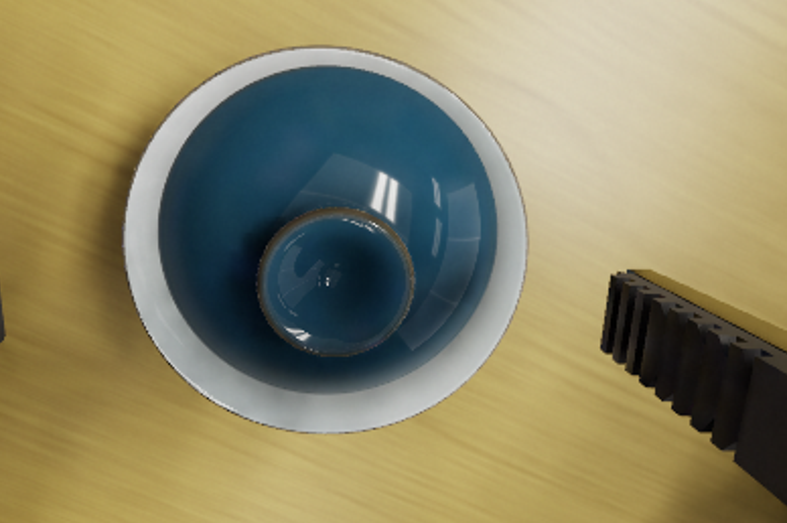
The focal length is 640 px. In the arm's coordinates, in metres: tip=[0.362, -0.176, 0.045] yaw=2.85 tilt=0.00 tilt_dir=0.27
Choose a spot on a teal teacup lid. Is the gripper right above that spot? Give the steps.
Teal teacup lid: pixel (287, 193)
Spot straight below the gripper: (307, 276)
Error right in the image ≈ -0.003 m
Error up in the image ≈ 0.014 m
Image right, in the arm's axes = (cos(yaw), sin(yaw)) = (cos(2.85), sin(2.85)) = (-0.958, 0.287)
Image up, in the arm's axes = (-sin(yaw), cos(yaw)) = (-0.287, -0.958)
Move = error right × image right + error up × image up = -0.003 × (-0.958, 0.287) + 0.014 × (-0.287, -0.958) = (-0.001, -0.014) m
New position = tip + move = (0.362, -0.176) + (-0.001, -0.014) = (0.361, -0.190) m
Distance to move = √((-0.001)² + (-0.014)²) = 0.014 m
Lined up (within 0.02 m)? 0.014 < 0.02, so yes
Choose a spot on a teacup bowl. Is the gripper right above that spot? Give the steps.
Teacup bowl: pixel (445, 376)
Spot straight below the gripper: (307, 276)
Error right in the image ≈ 0.031 m
Error up in the image ≈ -0.028 m
Image right, in the arm's axes = (cos(yaw), sin(yaw)) = (cos(2.85), sin(2.85)) = (-0.958, 0.287)
Image up, in the arm's axes = (-sin(yaw), cos(yaw)) = (-0.287, -0.958)
Move = error right × image right + error up × image up = 0.031 × (-0.958, 0.287) + (-0.028) × (-0.287, -0.958) = (-0.022, 0.036) m
New position = tip + move = (0.362, -0.176) + (-0.022, 0.036) = (0.340, -0.140) m
Distance to move = √((-0.022)² + 0.036²) = 0.042 m
Lined up (within 0.02 m)? 0.042 ≥ 0.02, so no
